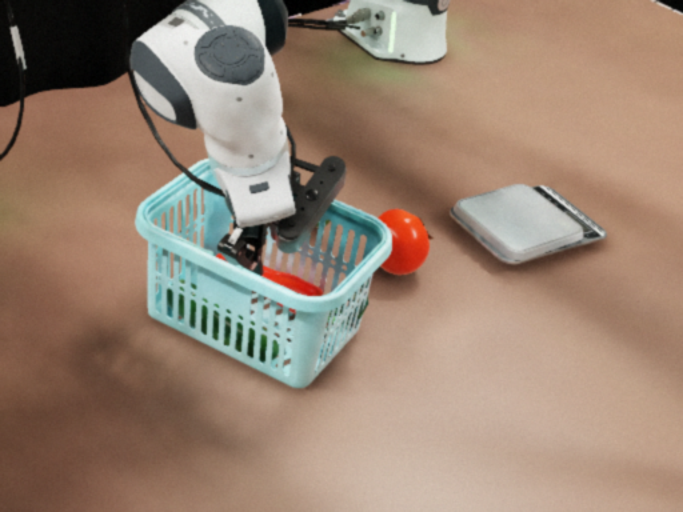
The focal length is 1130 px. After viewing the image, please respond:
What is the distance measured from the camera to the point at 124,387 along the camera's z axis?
1302 mm

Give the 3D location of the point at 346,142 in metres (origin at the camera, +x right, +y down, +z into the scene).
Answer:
(0.007, -0.182, 1.812)

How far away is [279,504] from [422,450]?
0.188m

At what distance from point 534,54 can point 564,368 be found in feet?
2.987

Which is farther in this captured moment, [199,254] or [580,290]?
[580,290]

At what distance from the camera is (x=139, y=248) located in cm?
151.4

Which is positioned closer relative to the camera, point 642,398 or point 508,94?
point 642,398

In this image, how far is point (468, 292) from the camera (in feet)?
5.047

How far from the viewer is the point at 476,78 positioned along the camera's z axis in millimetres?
2058

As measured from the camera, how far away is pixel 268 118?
1.143 m

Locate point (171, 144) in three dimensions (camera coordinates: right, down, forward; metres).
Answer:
(-0.259, -0.170, 1.726)

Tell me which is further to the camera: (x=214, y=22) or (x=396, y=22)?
(x=396, y=22)

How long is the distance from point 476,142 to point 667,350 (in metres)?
0.528

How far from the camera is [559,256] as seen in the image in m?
1.638

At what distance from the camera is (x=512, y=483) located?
1.267 metres

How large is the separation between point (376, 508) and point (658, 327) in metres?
0.538

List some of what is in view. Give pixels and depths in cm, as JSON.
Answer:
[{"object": "blue shopping basket", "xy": [208, 275], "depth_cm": 130.2}, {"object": "scale", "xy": [512, 218], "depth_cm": 163.0}]

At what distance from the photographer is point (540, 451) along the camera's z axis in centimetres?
131.4
